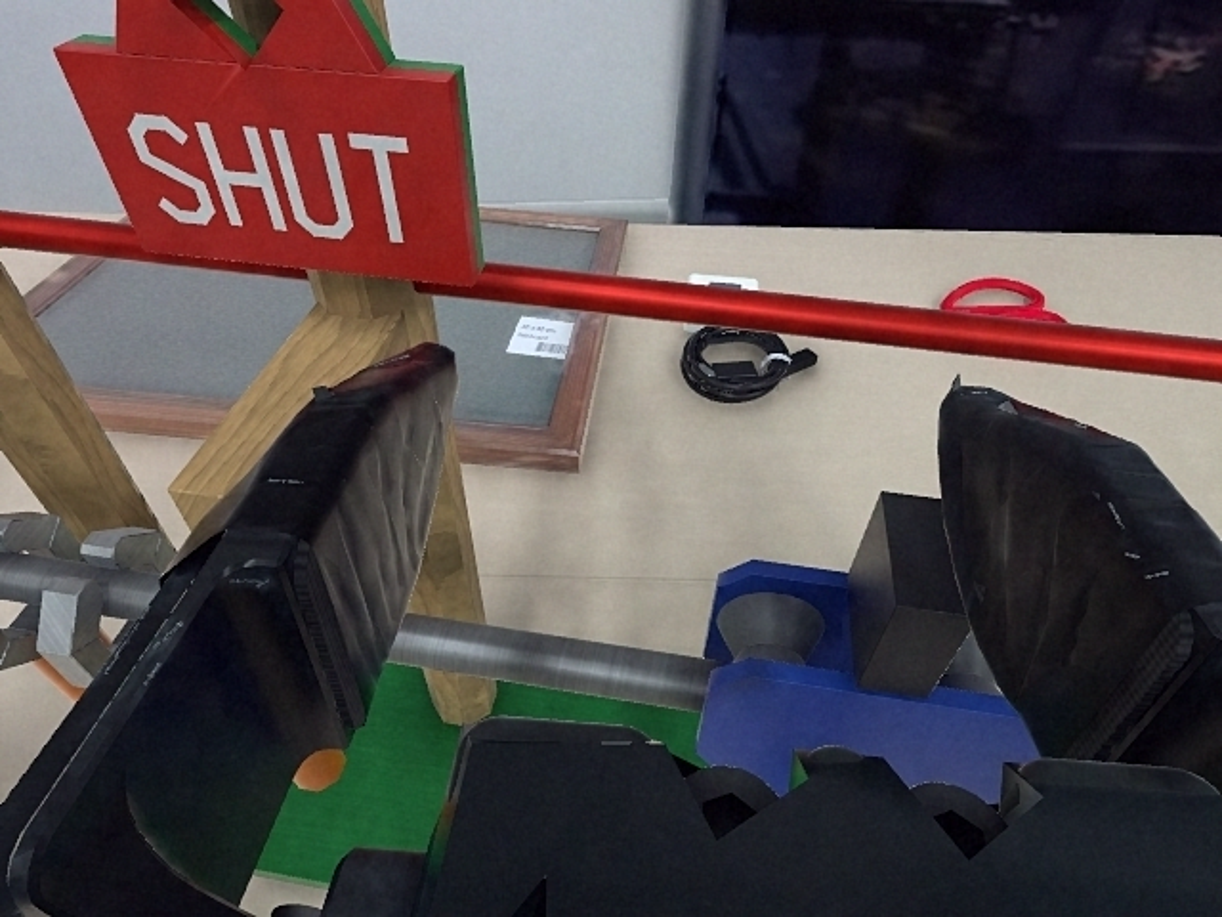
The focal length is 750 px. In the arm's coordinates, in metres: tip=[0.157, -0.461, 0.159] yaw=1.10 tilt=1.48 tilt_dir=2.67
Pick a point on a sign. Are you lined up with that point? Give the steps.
Sign: pixel (373, 123)
Going straight down, the gripper lands at: (634, 868)
Gap right in the picture ≈ -0.054 m
Gap up in the picture ≈ 0.033 m
Picture right, in the arm's axes = (cos(yaw), sin(yaw)) = (cos(1.10), sin(1.10)) = (0.454, 0.891)
Picture up, in the arm's axes = (-sin(yaw), cos(yaw)) = (-0.891, 0.454)
Move = gap right × picture right + gap up × picture up = -0.054 × (0.454, 0.891) + 0.033 × (-0.891, 0.454) = (-0.054, -0.033) m
Target = tip + move = (0.157, -0.461) + (-0.054, -0.033) = (0.103, -0.494) m
Length of the move = √((-0.054)² + (-0.033)²) = 0.063 m
Lined up (within 0.02 m)? 0.063 ≥ 0.02, so no
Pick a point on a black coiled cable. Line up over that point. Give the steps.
Black coiled cable: pixel (736, 381)
Going straight down, the gripper lands at: (634, 868)
Gap right in the picture ≈ 0.050 m
Gap up in the picture ≈ 0.270 m
Picture right, in the arm's axes = (cos(yaw), sin(yaw)) = (cos(1.10), sin(1.10)) = (0.454, 0.891)
Picture up, in the arm's axes = (-sin(yaw), cos(yaw)) = (-0.891, 0.454)
Move = gap right × picture right + gap up × picture up = 0.050 × (0.454, 0.891) + 0.270 × (-0.891, 0.454) = (-0.218, 0.167) m
Target = tip + move = (0.157, -0.461) + (-0.218, 0.167) = (-0.061, -0.294) m
Length of the move = √((-0.218)² + 0.167²) = 0.275 m
Lined up before the move (within 0.02 m)? 0.275 ≥ 0.02, so no
